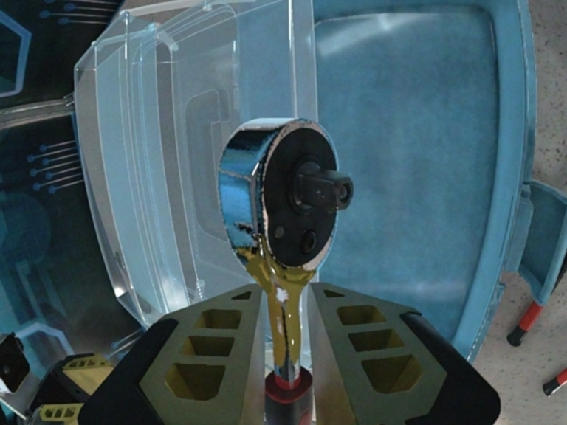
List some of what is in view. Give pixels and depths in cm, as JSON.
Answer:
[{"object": "ratchet wrench", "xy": [301, 180], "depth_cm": 5.4}]

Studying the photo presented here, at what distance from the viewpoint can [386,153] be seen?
0.613 ft

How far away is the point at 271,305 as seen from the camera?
7.1 cm

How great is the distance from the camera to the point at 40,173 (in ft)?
1.67

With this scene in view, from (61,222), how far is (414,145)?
0.74 meters

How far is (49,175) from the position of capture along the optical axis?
1.738 feet

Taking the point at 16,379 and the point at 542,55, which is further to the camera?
the point at 16,379

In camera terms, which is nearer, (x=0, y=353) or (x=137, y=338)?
(x=0, y=353)

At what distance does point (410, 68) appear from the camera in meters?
0.16

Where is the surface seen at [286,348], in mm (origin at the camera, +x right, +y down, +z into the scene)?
(1, 39, 75)

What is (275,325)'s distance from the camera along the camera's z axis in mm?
73

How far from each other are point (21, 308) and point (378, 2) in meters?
0.81

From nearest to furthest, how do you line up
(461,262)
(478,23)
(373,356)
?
1. (373,356)
2. (478,23)
3. (461,262)

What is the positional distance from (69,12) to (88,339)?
71.1 cm

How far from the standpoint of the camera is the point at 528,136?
8.1 cm

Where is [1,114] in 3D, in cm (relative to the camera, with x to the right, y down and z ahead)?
(-66.3, -23.0, 40.1)

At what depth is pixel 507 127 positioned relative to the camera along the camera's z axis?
0.11 meters

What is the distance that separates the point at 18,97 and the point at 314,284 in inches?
30.00
